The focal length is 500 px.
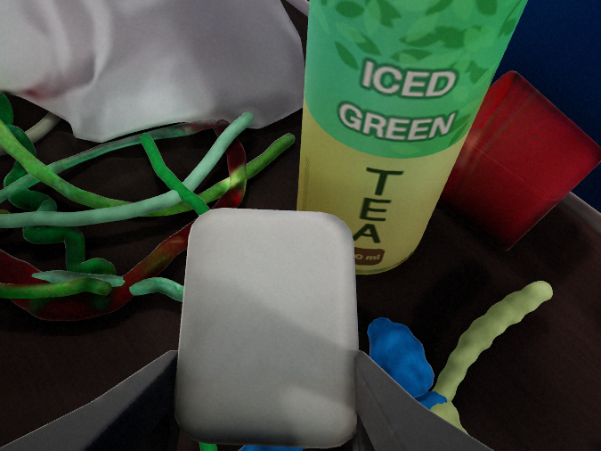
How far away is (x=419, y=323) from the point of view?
0.738 feet

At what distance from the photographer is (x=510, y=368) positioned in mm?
215

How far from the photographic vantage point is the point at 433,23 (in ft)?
0.40

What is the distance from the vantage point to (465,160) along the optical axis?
0.731 ft

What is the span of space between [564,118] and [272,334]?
18.2cm

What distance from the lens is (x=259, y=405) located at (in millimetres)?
107

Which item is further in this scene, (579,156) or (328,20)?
(579,156)

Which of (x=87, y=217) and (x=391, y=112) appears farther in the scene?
(x=87, y=217)

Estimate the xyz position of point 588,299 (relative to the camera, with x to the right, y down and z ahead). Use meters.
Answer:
(0.135, 0.035, 0.234)

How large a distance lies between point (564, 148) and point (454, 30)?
0.393 feet

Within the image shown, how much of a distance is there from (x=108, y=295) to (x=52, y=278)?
0.080 ft

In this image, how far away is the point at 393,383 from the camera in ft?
0.31

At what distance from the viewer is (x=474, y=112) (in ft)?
0.53

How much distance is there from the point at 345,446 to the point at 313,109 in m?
0.13

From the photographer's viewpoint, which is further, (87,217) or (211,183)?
(211,183)

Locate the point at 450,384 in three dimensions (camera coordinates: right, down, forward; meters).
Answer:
(0.059, 0.062, 0.197)

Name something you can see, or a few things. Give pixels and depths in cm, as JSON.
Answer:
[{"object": "white rounded block", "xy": [297, 330], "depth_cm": 11.2}, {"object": "long mint green strand", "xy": [81, 216], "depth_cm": 22.7}, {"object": "long dark green strand", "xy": [48, 291], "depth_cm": 20.5}]

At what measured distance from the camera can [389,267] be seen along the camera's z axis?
233 mm
